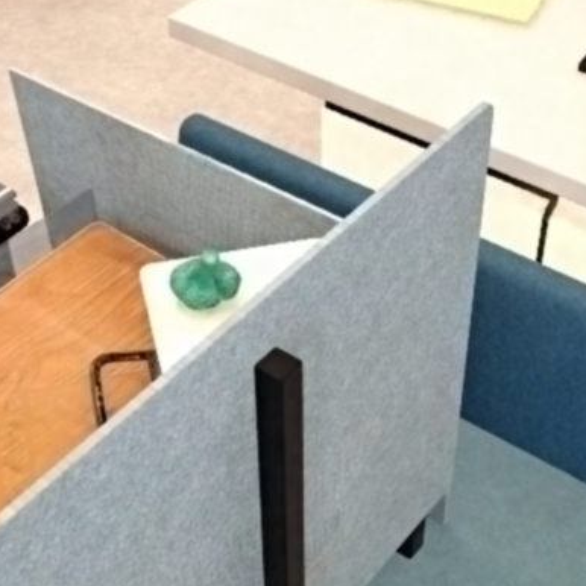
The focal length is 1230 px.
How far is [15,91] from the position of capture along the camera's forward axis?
3.953 feet

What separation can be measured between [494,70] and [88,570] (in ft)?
2.810

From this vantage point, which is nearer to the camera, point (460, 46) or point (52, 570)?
point (52, 570)

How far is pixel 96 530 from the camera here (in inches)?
25.41

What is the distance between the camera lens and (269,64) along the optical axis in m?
1.374

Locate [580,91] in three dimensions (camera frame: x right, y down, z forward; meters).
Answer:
(0.308, -0.216, 1.308)

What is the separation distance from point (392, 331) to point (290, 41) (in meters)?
0.626

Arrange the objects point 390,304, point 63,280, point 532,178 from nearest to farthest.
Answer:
1. point 390,304
2. point 63,280
3. point 532,178

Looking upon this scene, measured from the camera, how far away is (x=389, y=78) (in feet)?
4.372

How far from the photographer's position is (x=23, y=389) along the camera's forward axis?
1043mm

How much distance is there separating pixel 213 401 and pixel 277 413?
0.048 meters

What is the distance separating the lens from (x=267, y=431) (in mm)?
738

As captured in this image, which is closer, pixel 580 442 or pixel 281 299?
pixel 281 299

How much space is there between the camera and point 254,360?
0.709m

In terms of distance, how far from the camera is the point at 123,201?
3.932 ft

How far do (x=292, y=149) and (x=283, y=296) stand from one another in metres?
1.798

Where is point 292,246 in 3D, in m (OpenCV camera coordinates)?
(-0.001, -0.038, 1.017)

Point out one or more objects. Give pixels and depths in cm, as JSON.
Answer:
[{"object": "green broccoli", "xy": [208, 278], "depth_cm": 94.1}]
